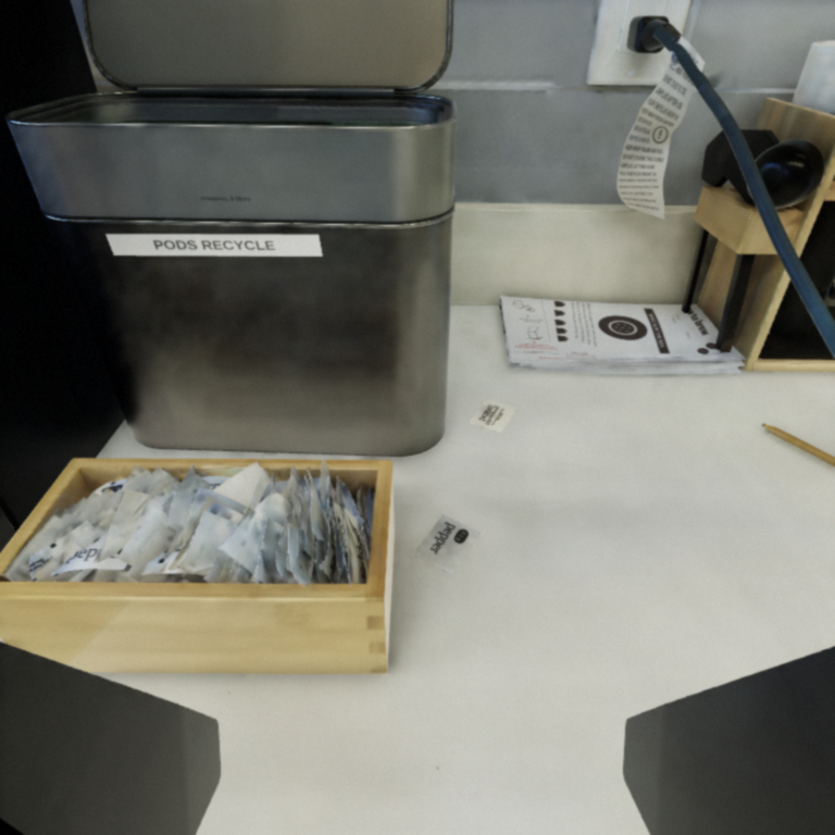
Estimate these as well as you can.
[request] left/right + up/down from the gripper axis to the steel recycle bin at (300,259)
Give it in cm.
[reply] left by 7 centimetres, up by 12 centimetres
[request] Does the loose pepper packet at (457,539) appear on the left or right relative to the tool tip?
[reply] right
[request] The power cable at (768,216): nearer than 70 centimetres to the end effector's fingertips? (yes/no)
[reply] yes
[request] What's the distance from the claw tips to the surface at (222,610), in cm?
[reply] 17 centimetres
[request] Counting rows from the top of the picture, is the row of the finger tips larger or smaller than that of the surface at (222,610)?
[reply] larger
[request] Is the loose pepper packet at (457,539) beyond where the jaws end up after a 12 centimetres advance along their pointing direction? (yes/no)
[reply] yes
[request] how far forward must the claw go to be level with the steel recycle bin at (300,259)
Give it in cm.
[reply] 23 centimetres
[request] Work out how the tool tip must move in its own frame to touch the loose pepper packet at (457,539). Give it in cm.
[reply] right by 2 centimetres, down by 5 centimetres, forward by 23 centimetres
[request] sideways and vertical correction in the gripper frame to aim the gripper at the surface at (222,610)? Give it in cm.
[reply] left by 8 centimetres, down by 4 centimetres
